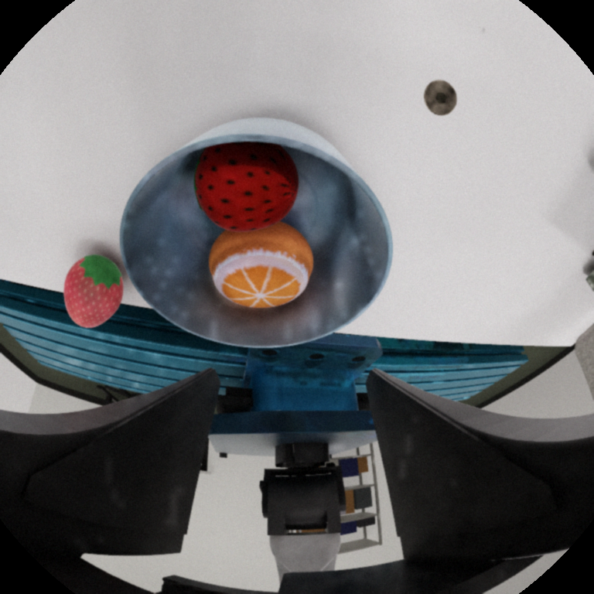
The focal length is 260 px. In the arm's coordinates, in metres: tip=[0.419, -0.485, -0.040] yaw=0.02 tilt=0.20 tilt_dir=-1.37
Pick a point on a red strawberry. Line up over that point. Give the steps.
Red strawberry: pixel (84, 281)
Where the gripper would land: (290, 296)
Offset right in the image ≈ -0.135 m
Offset up in the image ≈ 0.014 m
Image right, in the arm's axes = (cos(yaw), sin(yaw)) = (cos(0.02), sin(0.02)) = (1.000, 0.020)
Image up, in the arm's axes = (-sin(yaw), cos(yaw)) = (-0.020, 1.000)
Move = offset right × image right + offset up × image up = -0.135 × (1.000, 0.020) + 0.014 × (-0.020, 1.000) = (-0.135, 0.011) m
Goal = tip + move = (0.419, -0.485) + (-0.135, 0.011) = (0.284, -0.474) m
Length of the move = √((-0.135)² + 0.011²) = 0.135 m
Lined up before the move (within 0.02 m)? 0.135 ≥ 0.02, so no
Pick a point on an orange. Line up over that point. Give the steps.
Orange: pixel (261, 267)
Where the gripper would land: (290, 296)
Offset right in the image ≈ -0.012 m
Offset up in the image ≈ 0.025 m
Image right, in the arm's axes = (cos(yaw), sin(yaw)) = (cos(0.02), sin(0.02)) = (1.000, 0.020)
Image up, in the arm's axes = (-sin(yaw), cos(yaw)) = (-0.020, 1.000)
Move = offset right × image right + offset up × image up = -0.012 × (1.000, 0.020) + 0.025 × (-0.020, 1.000) = (-0.013, 0.025) m
Goal = tip + move = (0.419, -0.485) + (-0.013, 0.025) = (0.406, -0.460) m
Length of the move = √((-0.013)² + 0.025²) = 0.028 m
Lined up before the move (within 0.02 m)? 0.028 ≥ 0.02, so no
